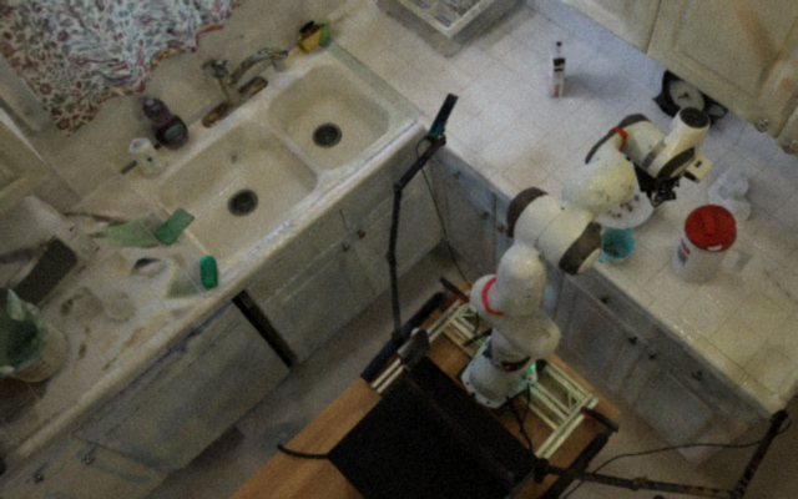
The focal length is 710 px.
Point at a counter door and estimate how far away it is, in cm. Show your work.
Location: (576, 312)
Edge pixels: (558, 306), (633, 369)
Apparent size = sqrt((633 - 558)^2 + (369 - 306)^2) = 98 px
Actual size: about 33.4 cm
Depth = focal length * actual size / apparent size = 710 * 33.4 / 98 = 242.0 cm
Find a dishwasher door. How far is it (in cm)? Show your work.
Location: (246, 366)
Edge pixels: (123, 453), (261, 336)
Apparent size = sqrt((261 - 123)^2 + (453 - 336)^2) = 181 px
Actual size: about 60.4 cm
Depth = focal length * actual size / apparent size = 710 * 60.4 / 181 = 236.9 cm
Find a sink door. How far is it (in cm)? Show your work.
Location: (327, 302)
Edge pixels: (280, 334), (361, 267)
Apparent size = sqrt((361 - 280)^2 + (334 - 267)^2) = 105 px
Actual size: about 39.4 cm
Depth = focal length * actual size / apparent size = 710 * 39.4 / 105 = 266.4 cm
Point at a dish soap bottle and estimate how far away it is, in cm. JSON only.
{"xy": [176, 130], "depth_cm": 242.0}
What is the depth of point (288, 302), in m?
2.526
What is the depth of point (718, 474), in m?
2.668
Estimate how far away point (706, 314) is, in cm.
199.7
